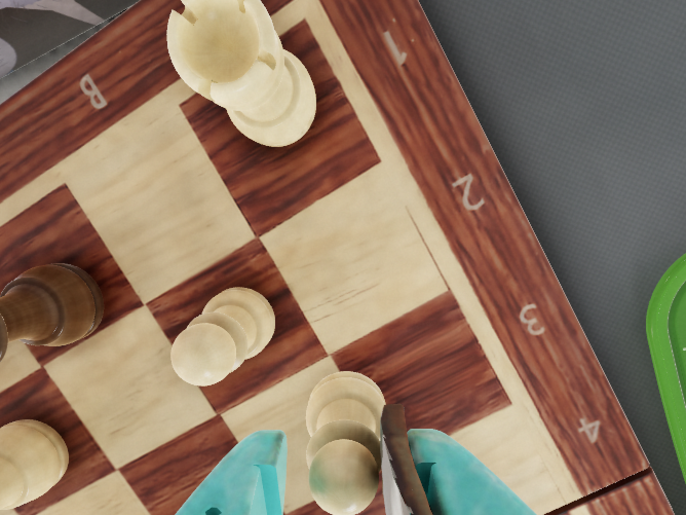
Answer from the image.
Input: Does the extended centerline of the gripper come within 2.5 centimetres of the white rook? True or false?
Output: false
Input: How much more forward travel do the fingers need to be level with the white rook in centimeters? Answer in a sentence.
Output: Projected onto the approach axis, the distance from the fingertips to the white rook comes to 2.1 centimetres.
